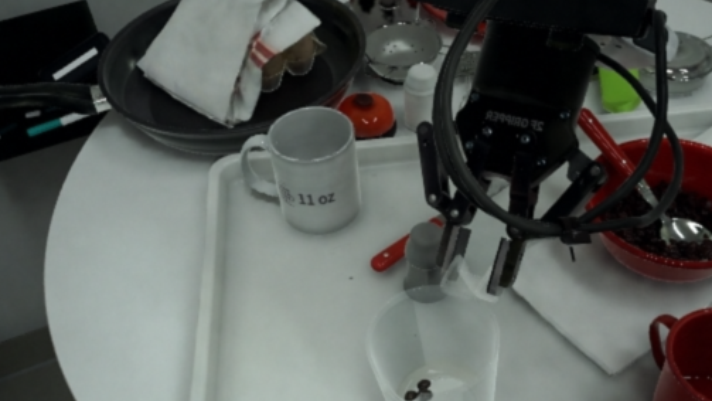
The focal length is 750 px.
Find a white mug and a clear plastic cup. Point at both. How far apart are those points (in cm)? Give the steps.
White mug: pixel (319, 148), depth ≈ 76.1 cm
Clear plastic cup: pixel (456, 326), depth ≈ 50.7 cm
Gap in the image plane ≈ 18.7 cm
Depth gap = 76.1 - 50.7 = 25.4 cm
Straight-line distance = sqrt(gap in the image plane^2 + depth gap^2) = sqrt(18.7^2 + 25.4^2) = 31.5 cm
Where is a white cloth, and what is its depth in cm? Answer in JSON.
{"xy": [242, 37], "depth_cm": 85.2}
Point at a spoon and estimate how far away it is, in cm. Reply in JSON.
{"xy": [596, 128], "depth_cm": 70.6}
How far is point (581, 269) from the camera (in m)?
0.689
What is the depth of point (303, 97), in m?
0.902
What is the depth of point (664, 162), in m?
0.730
